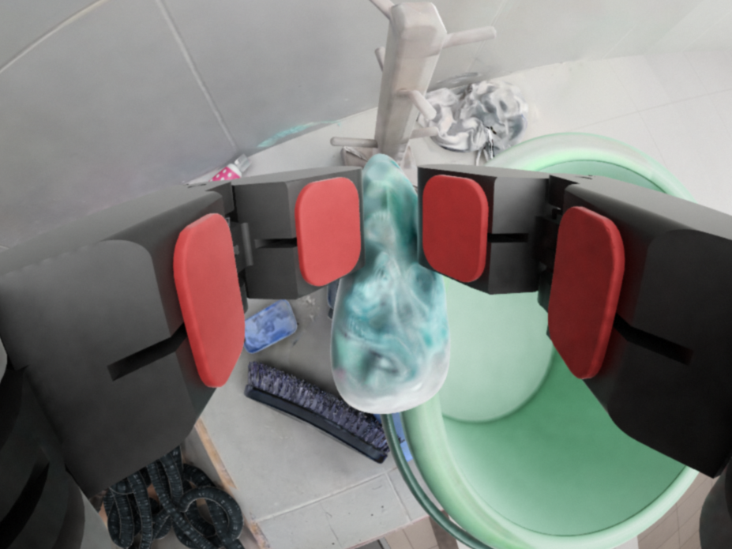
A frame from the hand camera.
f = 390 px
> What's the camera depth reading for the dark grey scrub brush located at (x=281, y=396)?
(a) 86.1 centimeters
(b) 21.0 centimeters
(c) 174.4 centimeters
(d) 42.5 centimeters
(d) 42.5 centimeters
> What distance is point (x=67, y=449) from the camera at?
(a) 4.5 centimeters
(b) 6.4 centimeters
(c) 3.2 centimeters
(a) 4.5 centimeters
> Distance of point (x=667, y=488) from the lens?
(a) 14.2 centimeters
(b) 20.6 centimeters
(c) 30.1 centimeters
(b) 20.6 centimeters
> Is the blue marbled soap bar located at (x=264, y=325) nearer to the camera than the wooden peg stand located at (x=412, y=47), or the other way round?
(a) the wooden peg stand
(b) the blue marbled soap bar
(a) the wooden peg stand
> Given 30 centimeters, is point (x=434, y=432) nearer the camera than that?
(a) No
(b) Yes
(b) Yes
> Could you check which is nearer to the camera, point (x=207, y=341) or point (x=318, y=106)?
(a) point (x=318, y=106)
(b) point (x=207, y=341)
(b) point (x=207, y=341)
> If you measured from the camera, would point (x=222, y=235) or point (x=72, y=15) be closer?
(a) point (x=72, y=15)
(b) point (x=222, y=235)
(b) point (x=222, y=235)
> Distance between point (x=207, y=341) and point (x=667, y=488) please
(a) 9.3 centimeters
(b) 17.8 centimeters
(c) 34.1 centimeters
(c) 34.1 centimeters
